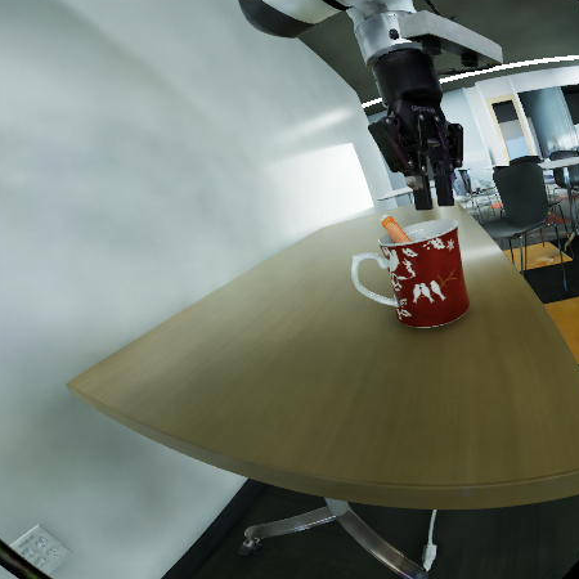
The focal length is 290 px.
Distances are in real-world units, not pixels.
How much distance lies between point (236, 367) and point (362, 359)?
156 mm

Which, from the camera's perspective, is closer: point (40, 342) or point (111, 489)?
point (40, 342)

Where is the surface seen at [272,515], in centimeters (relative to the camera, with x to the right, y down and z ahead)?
(-4.0, 77.6, 78.8)

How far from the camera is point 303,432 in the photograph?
0.666ft

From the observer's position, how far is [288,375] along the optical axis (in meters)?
0.292

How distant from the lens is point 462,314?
270 millimetres

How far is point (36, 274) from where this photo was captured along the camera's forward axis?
43.7cm

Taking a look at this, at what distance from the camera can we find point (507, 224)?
153.3cm

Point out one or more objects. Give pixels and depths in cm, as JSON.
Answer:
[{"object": "red mug", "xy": [413, 278], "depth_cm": 27.1}, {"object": "chair", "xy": [521, 182], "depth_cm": 136.0}]

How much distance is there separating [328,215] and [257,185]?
763 millimetres

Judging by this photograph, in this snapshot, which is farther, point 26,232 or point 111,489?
point 111,489

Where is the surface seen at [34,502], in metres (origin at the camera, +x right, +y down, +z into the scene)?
(-0.512, 0.457, 0.313)

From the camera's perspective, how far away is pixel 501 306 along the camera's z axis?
25.4 cm

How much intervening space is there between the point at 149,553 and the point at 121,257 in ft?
2.698

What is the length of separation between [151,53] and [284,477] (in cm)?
124.5

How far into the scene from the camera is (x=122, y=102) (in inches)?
25.17

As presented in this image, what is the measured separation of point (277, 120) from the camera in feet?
4.812

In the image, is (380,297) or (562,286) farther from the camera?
(562,286)
